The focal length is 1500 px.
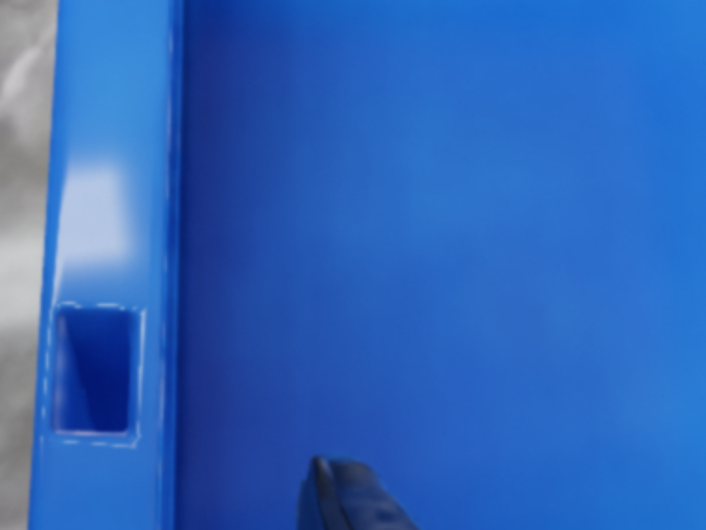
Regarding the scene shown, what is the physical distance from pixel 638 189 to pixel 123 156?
150mm

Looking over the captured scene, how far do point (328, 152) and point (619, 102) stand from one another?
55mm

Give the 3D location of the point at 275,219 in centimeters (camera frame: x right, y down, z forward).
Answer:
(-1.3, -0.8, 26.0)

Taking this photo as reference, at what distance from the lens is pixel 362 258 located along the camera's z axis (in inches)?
10.22

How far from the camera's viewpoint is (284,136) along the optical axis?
266 mm

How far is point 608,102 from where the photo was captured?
0.910 ft

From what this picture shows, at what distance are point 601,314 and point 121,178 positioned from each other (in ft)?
0.456

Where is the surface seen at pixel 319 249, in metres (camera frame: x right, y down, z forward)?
(-0.006, -0.003, 0.259)

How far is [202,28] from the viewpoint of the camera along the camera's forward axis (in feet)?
0.889

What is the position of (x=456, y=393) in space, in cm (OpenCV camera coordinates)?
(1.7, 2.2, 25.3)

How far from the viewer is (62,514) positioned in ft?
0.421

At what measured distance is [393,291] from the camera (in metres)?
0.258

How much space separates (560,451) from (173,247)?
0.284ft

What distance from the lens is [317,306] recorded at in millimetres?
255

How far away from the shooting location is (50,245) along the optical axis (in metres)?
0.137

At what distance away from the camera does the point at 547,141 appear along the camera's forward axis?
0.895ft
